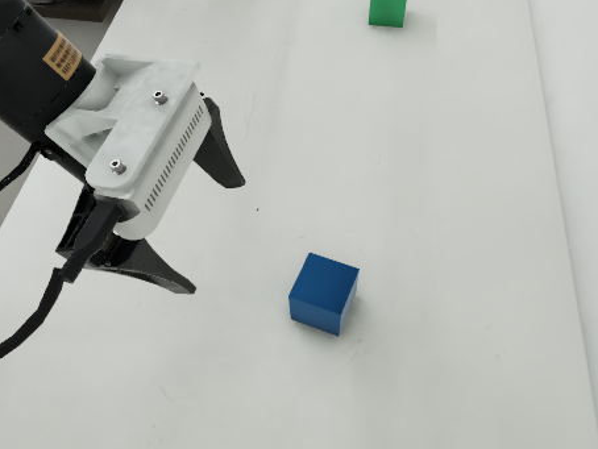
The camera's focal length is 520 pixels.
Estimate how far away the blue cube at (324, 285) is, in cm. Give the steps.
Real span ≈ 6.7 cm
Endpoints: (310, 326), (334, 260)
Span in pixels = √((334 − 310)² + (326 − 260)²) = 70 px
Depth = focal length × real span / span in pixels = 520 × 6.7 / 70 = 49.8 cm
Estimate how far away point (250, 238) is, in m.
0.550
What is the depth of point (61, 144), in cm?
28.0
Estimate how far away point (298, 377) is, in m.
0.472
